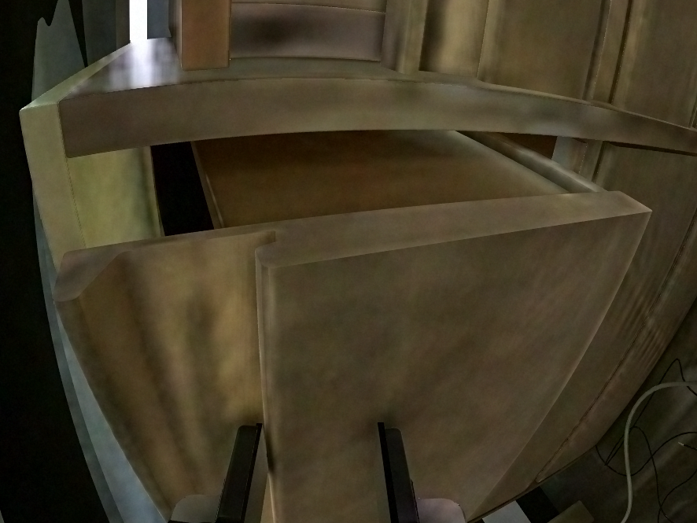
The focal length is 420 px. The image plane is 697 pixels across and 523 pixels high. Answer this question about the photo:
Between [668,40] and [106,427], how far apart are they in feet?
2.249

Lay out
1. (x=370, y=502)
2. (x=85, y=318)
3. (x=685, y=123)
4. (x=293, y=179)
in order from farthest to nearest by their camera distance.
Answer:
(x=685, y=123)
(x=370, y=502)
(x=293, y=179)
(x=85, y=318)

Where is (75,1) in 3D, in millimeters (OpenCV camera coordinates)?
(-462, -449, 510)

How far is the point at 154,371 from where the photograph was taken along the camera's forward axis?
9.4cm

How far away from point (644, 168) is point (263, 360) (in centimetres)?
28.9

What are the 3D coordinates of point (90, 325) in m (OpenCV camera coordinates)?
(-0.048, 0.012, 0.067)

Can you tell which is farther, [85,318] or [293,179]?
[293,179]

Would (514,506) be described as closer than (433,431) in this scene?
No

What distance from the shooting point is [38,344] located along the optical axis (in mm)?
328

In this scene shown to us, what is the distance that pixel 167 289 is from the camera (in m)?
0.084

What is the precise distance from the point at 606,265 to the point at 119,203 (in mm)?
243

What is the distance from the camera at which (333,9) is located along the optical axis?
12.7 cm

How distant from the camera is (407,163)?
16.0 centimetres

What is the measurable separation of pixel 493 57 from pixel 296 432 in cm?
14.6

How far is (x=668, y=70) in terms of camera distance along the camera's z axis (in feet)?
0.610

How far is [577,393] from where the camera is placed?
424 millimetres

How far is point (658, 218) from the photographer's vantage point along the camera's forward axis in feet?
0.952
